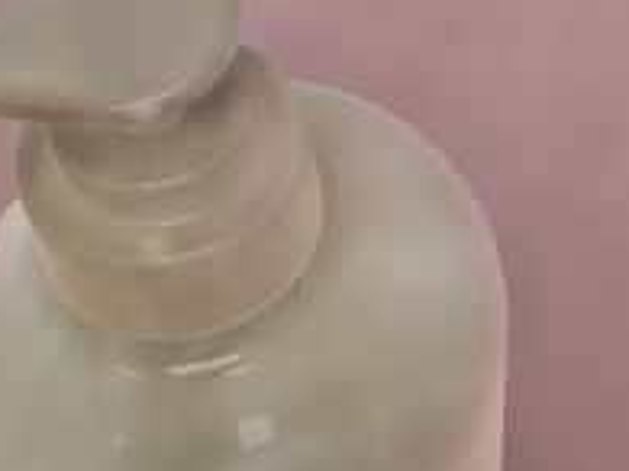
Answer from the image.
Distance of the spot at pixel (366, 388) relative to the spot at pixel (614, 95)?
[1] 1.7 inches
[2] 3.5 inches
[3] 7.3 inches
3
Please report the distance between the lens and the spot at pixel (543, 379).
[1] 35.4 inches
[2] 8.1 inches
[3] 13.3 inches
[4] 21.7 inches
3
So how far is the spot at pixel (330, 188) from the spot at pixel (227, 314)?
[1] 0.2 inches
[2] 0.9 inches
[3] 0.4 inches
2
From this vantage point, how far off is the spot at pixel (366, 388)?
[1] 14.3 inches
[2] 7.9 inches
2
Which is nearer to us in this shot, the spot at pixel (614, 95) or the spot at pixel (227, 314)?
[1] the spot at pixel (227, 314)
[2] the spot at pixel (614, 95)
1
Find the depth of the spot at pixel (62, 424).
[1] 11.5 inches
[2] 7.9 inches
2
How far into the scene is the spot at pixel (330, 188), counting from the camera?
[1] 15.0 inches
[2] 8.1 inches
[3] 27.7 inches
[4] 4.4 inches
2
Checking: how far is the spot at pixel (417, 401) from my camera right now?
[1] 20.6 inches
[2] 12.9 inches
[3] 8.1 inches
3
